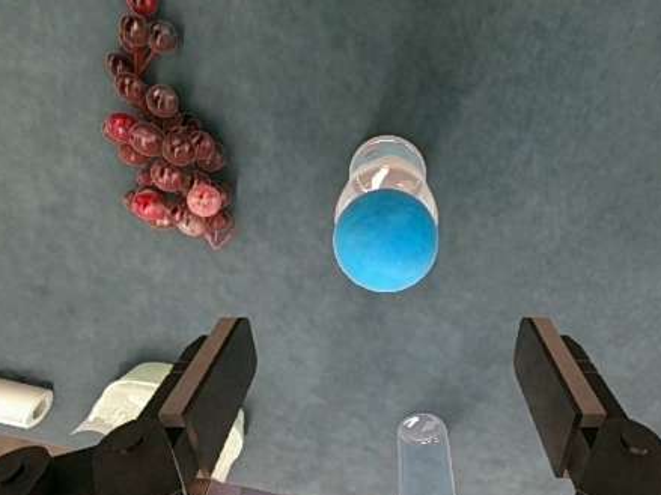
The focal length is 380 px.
nearest pick (the point at column 535, row 20, the point at column 456, row 218) = The point at column 535, row 20.
depth to the point at column 65, row 381 = 17.6 inches.
estimated depth of the point at column 482, row 363 = 14.5 inches.
